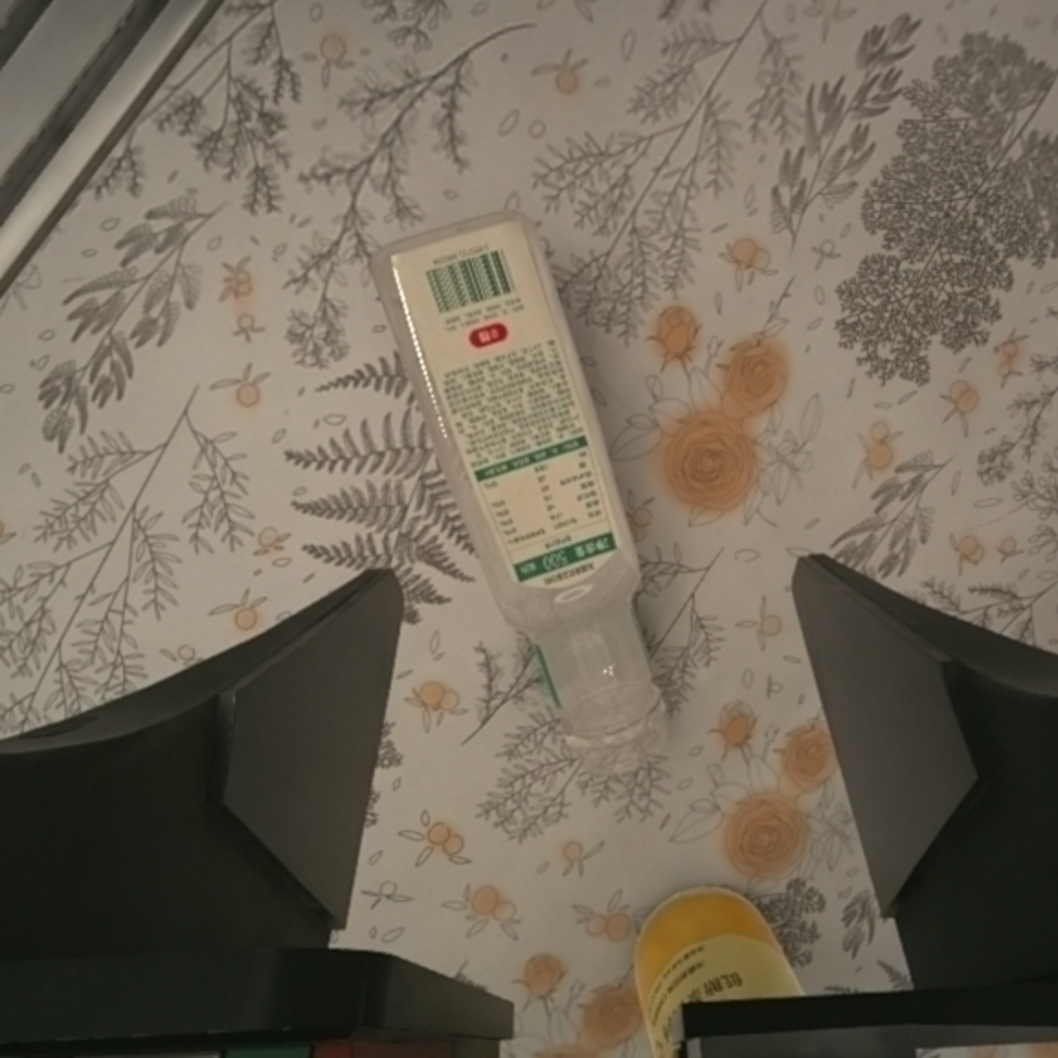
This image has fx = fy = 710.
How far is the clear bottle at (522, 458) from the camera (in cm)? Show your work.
Actual size ≈ 20.1 cm
Edges: (445, 226), (627, 771)
Size in pixels = √((627 - 445)² + (771 - 226)²) = 575 px
Distance from the camera = focal length · actual size / size in pixels = 710 · 20.1 / 575 = 24.8 cm
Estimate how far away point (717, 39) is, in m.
0.293
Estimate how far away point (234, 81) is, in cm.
27.0
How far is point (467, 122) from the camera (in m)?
0.282
